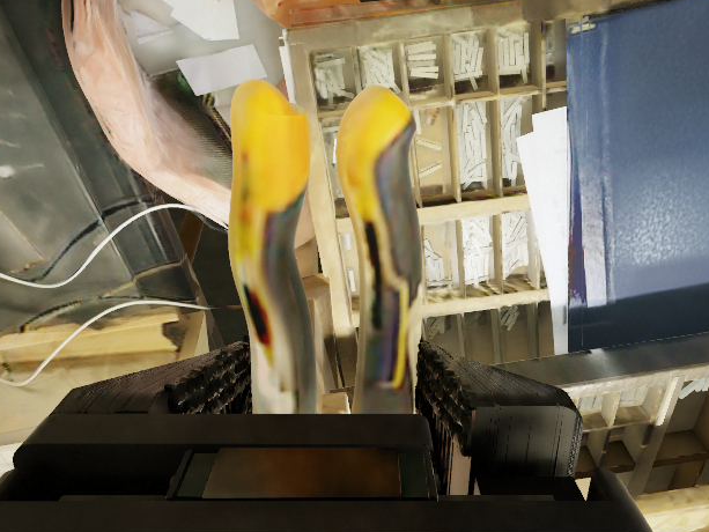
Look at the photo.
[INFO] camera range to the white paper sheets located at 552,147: 441 mm.
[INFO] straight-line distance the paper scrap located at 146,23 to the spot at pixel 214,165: 186 mm.
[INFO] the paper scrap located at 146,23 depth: 557 mm.
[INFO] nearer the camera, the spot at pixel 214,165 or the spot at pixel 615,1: The spot at pixel 615,1.
